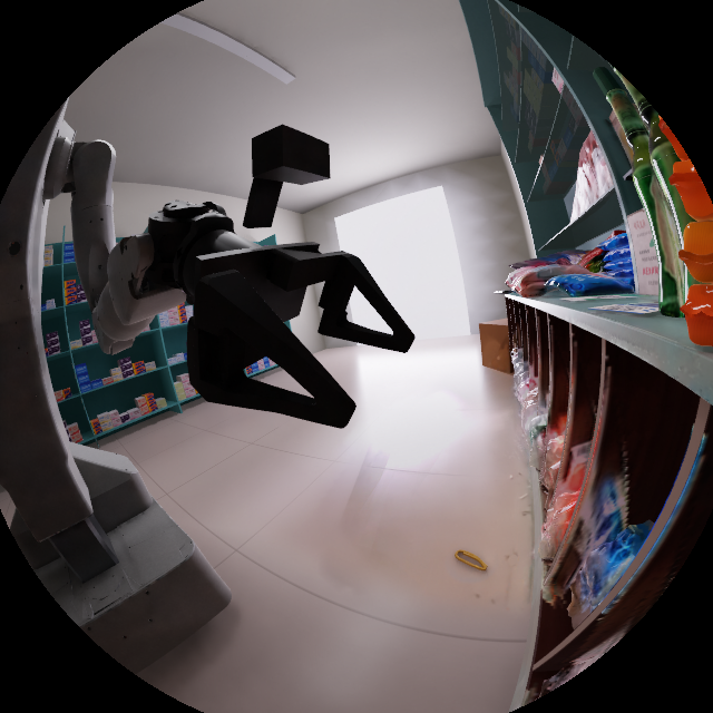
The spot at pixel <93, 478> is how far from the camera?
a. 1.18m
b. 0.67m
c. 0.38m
c
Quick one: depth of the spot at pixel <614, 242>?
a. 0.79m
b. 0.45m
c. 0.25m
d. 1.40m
b
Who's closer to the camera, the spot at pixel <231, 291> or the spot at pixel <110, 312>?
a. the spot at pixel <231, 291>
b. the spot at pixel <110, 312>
a
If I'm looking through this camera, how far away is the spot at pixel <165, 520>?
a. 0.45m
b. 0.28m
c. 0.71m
a
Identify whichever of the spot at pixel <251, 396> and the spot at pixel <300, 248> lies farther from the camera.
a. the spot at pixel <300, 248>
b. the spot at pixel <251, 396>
a
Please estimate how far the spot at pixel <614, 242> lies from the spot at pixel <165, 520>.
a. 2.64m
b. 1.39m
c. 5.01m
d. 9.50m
b
